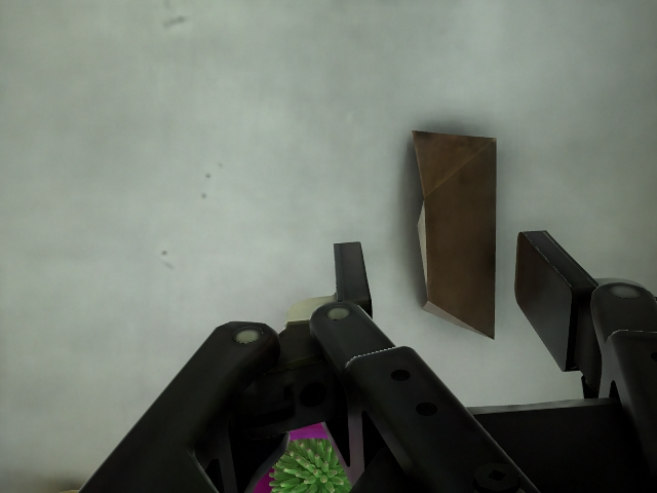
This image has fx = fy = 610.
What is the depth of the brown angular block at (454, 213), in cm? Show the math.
True size ≈ 6.0 cm
Endpoints: (454, 134), (454, 324)
Size in the image = 324 - 134 = 190 px
Distance from the camera = focal length * true size / size in the image = 610 * 6.0 / 190 = 19.3 cm
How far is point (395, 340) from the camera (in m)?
0.219
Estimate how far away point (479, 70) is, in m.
0.182
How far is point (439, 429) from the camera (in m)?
0.083
